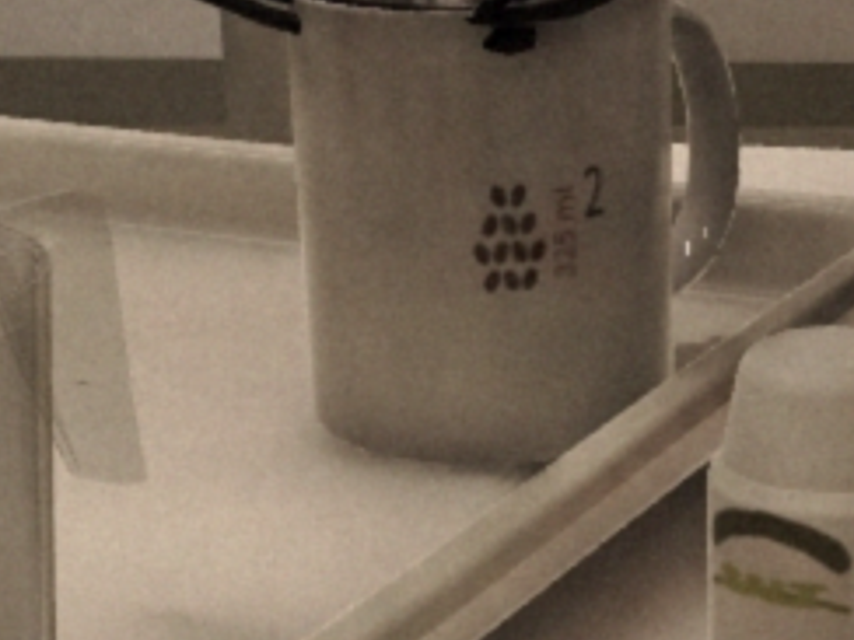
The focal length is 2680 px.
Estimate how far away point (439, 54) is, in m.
0.534
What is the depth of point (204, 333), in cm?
66.1
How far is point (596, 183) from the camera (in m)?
0.553
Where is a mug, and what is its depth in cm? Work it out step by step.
Location: (498, 271)
Endpoints: (511, 56), (539, 461)
Size in the image = √((539 - 511)² + (461 - 56)²) = 406 px
Physical size ≈ 8.6 cm
Depth = focal length · physical size / size in the image = 2680 · 8.6 / 406 = 56.8 cm
